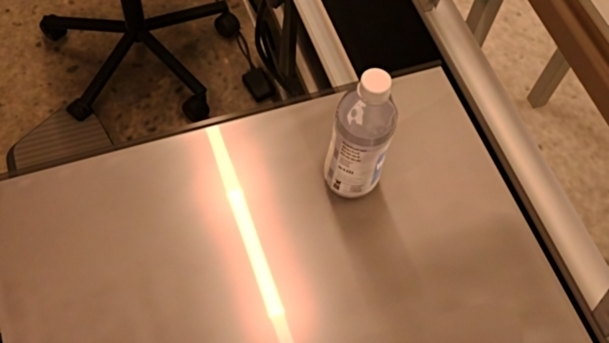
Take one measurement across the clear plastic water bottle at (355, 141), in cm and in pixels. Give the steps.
True span: about 6.1 cm
Edges: (332, 136), (386, 149)
Span in pixels = sqrt((386 - 332)^2 + (149 - 136)^2) = 56 px
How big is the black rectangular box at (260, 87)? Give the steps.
True span: about 8.8 cm
Edges: (249, 71), (268, 98)
Span in pixels = sqrt((268 - 249)^2 + (98 - 71)^2) = 33 px
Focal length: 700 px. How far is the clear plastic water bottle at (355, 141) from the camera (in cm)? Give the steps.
Distance = focal length * true span / span in pixels = 700 * 6.1 / 56 = 76.2 cm
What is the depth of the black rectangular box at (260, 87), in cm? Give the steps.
Distance = focal length * true span / span in pixels = 700 * 8.8 / 33 = 186.7 cm
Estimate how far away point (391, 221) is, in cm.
83.4
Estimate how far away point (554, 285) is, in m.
0.810
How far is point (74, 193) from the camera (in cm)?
82.1
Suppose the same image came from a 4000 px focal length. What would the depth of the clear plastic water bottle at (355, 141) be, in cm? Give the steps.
Distance = focal length * true span / span in pixels = 4000 * 6.1 / 56 = 435.7 cm
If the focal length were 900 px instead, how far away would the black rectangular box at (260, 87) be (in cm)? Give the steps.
Distance = focal length * true span / span in pixels = 900 * 8.8 / 33 = 240.0 cm
